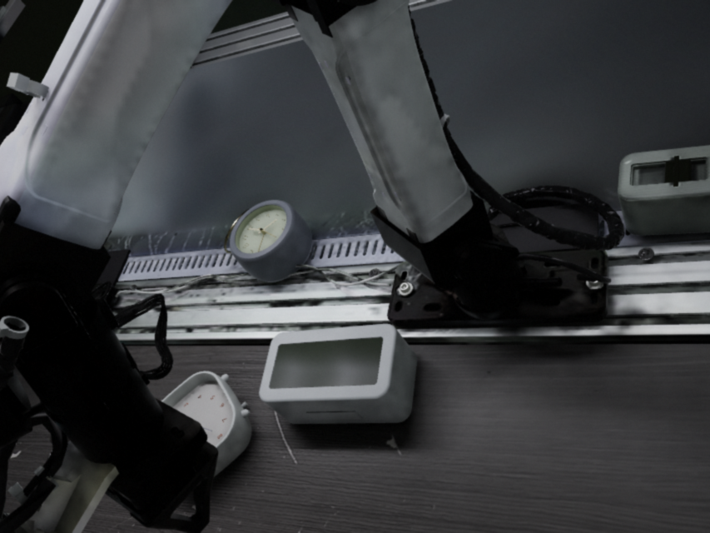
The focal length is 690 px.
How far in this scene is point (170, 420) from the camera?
0.473 metres

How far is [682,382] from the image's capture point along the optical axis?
540mm

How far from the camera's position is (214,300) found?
2.674ft

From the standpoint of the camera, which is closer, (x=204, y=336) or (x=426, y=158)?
(x=426, y=158)

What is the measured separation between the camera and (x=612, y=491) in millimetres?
518

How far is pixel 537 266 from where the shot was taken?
63.6 centimetres

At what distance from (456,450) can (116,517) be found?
363 millimetres

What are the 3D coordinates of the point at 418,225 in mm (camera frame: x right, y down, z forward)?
(46, -30, 505)

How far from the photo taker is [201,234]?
0.894m

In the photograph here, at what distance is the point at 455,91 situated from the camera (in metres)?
0.835

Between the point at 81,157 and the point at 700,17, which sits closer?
the point at 81,157

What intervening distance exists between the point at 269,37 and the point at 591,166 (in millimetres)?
618

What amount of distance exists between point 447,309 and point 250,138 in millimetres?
451

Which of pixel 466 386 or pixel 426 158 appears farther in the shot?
pixel 466 386

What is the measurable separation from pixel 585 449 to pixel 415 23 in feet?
2.071

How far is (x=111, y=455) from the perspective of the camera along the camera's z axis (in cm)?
44.2

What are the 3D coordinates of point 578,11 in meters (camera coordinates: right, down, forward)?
(0.262, -0.300, 0.821)
